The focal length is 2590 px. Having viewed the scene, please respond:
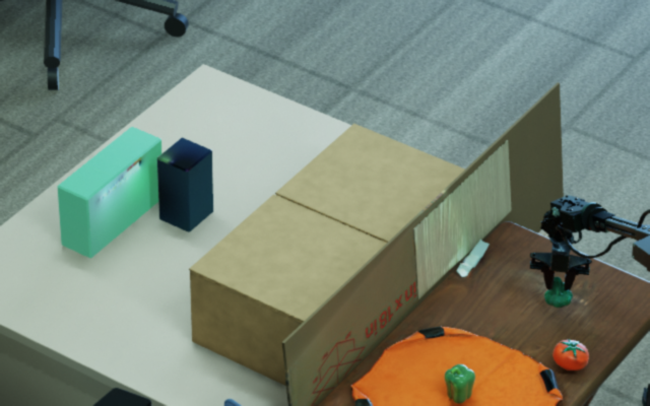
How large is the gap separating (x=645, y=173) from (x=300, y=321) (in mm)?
1840

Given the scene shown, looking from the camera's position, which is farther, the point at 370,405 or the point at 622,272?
the point at 622,272

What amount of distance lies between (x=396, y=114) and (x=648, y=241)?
215.6 cm

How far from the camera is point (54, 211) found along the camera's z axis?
478.3 centimetres

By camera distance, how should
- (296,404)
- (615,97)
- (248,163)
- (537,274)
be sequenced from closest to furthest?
1. (296,404)
2. (537,274)
3. (248,163)
4. (615,97)

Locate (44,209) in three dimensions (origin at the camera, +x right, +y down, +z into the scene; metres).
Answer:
(-0.519, 0.012, 4.787)

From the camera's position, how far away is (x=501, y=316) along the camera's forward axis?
14.402 ft

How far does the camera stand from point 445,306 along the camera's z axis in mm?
4409

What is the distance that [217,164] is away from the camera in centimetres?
489.8

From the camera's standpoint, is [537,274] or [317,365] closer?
[317,365]

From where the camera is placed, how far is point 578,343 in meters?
4.27

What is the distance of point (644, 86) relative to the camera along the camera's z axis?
244.54 inches

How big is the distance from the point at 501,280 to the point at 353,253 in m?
0.26

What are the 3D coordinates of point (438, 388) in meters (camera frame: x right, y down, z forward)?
(0.186, 0.304, 4.243)

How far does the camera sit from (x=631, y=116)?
6.12m

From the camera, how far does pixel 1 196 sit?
5859mm

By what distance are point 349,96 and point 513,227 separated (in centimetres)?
164.3
